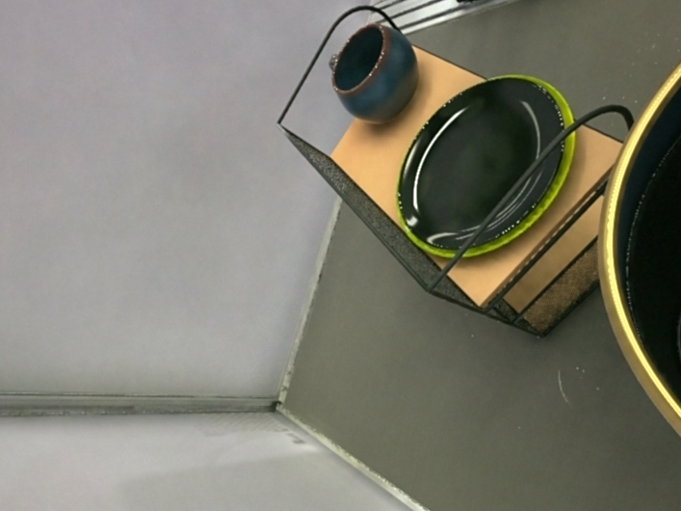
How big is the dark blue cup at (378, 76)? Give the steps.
Physical size ≈ 9.3 cm
Edge pixels: (345, 43), (407, 104)
Size in pixels = √((407 − 345)² + (104 − 43)²) = 87 px
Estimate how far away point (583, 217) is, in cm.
43.0
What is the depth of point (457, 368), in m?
0.508
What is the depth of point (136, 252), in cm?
57.9
